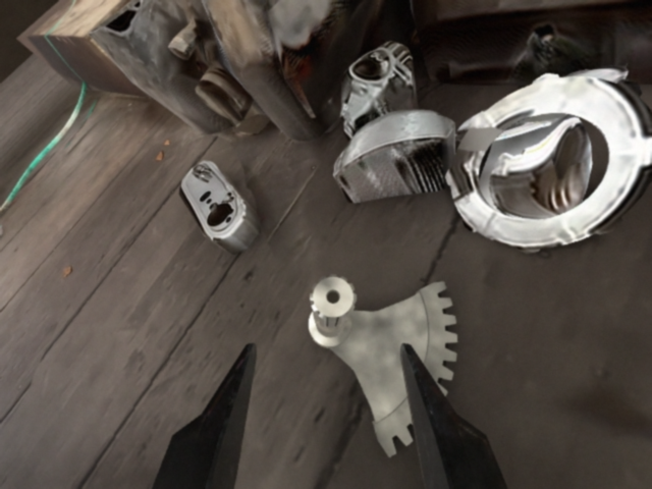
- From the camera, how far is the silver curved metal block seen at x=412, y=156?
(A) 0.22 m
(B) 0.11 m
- A
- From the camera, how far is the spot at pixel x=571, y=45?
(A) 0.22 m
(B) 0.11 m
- A
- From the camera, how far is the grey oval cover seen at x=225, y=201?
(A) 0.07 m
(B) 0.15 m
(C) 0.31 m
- C
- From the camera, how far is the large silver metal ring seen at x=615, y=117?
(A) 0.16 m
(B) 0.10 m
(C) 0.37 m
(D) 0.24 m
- A
